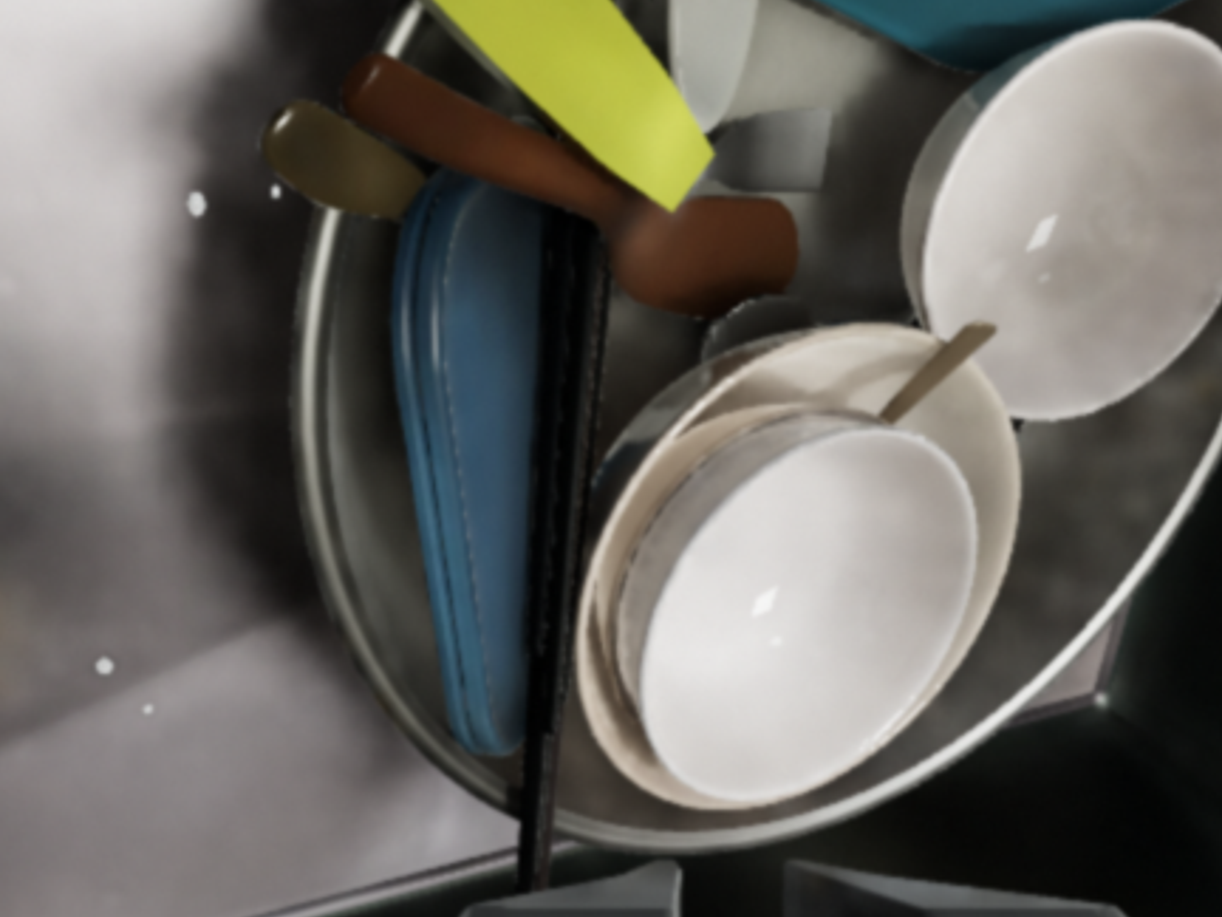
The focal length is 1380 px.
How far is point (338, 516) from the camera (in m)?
0.294
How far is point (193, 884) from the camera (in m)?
0.398
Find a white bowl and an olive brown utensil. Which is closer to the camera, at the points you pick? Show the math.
White bowl: at (810, 544), depth ≈ 41.9 cm
Olive brown utensil: at (326, 145), depth ≈ 24.0 cm
Compare the depths: 24.0 < 41.9
Answer: olive brown utensil
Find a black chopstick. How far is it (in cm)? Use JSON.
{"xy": [572, 403], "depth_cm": 33.7}
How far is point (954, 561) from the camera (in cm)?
39.9
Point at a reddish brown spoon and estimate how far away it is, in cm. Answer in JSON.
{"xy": [688, 275], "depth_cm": 37.9}
